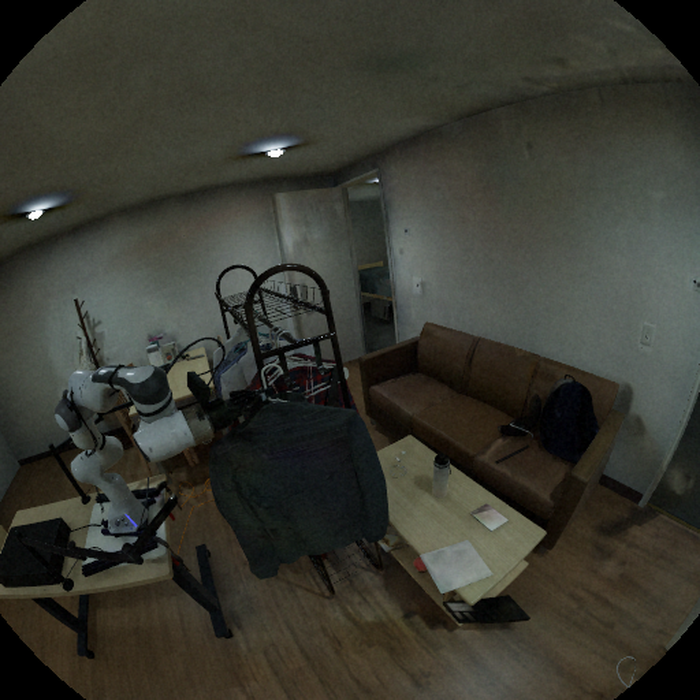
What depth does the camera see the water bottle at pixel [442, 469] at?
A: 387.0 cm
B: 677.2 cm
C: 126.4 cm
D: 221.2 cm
C
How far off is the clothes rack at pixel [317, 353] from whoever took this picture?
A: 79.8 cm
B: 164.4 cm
A
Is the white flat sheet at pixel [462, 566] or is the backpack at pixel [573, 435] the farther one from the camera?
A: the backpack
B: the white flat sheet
A
